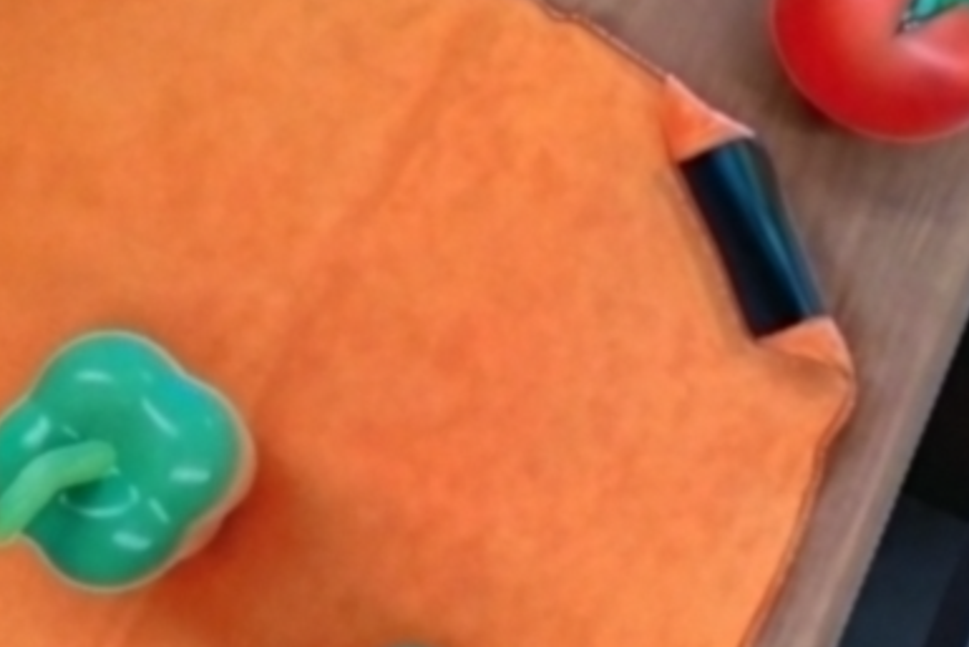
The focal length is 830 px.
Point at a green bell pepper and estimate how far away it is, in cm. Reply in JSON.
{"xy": [147, 449], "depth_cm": 15.0}
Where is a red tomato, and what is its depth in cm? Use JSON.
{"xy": [899, 28], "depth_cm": 17.2}
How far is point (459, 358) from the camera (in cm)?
20.7
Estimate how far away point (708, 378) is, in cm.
20.6
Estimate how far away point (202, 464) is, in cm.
15.0
